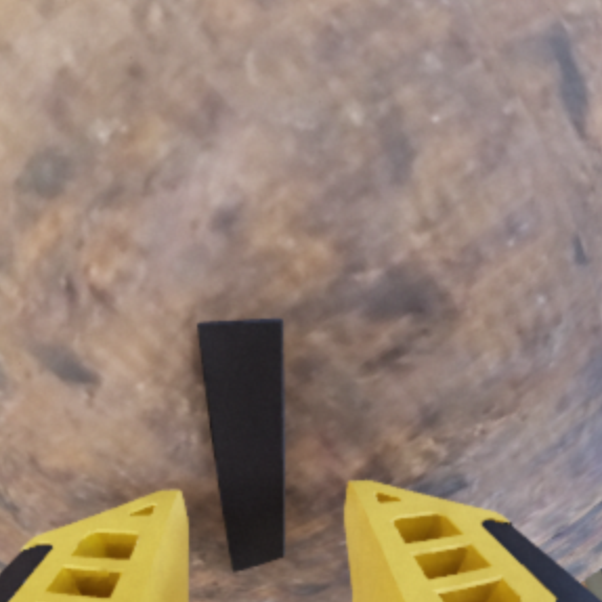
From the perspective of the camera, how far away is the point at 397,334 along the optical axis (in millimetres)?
85

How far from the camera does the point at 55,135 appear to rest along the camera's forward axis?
6.3cm

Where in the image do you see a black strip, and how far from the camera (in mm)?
[233,416], 86 mm

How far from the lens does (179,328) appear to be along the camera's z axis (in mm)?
80

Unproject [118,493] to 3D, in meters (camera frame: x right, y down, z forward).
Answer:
(-0.046, 0.049, 0.094)

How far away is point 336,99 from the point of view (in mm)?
67

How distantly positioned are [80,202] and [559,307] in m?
0.102

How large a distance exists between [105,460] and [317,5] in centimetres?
10.5

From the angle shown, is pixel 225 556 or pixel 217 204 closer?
pixel 217 204

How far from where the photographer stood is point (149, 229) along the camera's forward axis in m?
0.072

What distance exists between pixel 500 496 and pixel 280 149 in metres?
0.112

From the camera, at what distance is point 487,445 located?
0.101m

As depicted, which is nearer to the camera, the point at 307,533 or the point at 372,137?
the point at 372,137

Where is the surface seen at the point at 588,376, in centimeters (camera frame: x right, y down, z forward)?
(7.8, 1.7, 9.7)

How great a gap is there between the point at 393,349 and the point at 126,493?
0.245 ft

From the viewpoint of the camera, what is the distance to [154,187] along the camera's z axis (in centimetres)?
6.9

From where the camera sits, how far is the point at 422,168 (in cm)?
7.3
